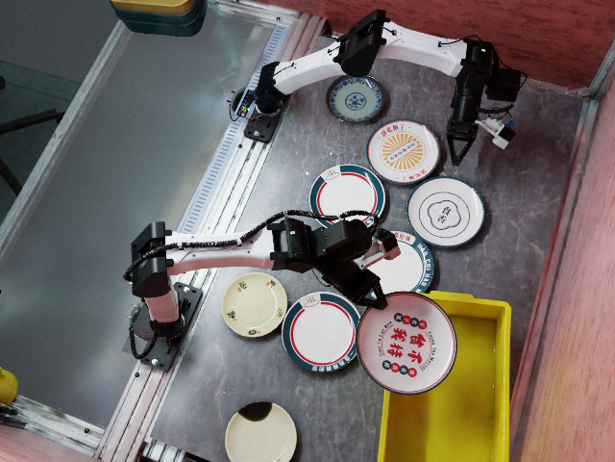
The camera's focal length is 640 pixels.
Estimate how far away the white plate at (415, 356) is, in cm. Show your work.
Real size ≈ 19.5 cm
Edge pixels: (366, 373), (446, 314)
Size in the image = √((446 - 366)² + (373 - 314)²) = 99 px
Depth = focal length · real size / size in the image = 640 · 19.5 / 99 = 126.1 cm
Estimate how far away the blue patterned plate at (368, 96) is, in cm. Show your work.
Real size ≈ 15.1 cm
Edge pixels: (325, 99), (385, 99)
Size in the image = 385 - 325 = 60 px
Depth = focal length · real size / size in the image = 640 · 15.1 / 60 = 161.1 cm
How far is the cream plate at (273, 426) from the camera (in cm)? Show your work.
Real size ≈ 14.8 cm
Edge pixels: (226, 431), (295, 431)
Size in the image = 295 - 226 = 69 px
Depth = focal length · real size / size in the image = 640 · 14.8 / 69 = 137.3 cm
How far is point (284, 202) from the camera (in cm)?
156.5
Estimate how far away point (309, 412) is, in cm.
137.4
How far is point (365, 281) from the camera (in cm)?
116.3
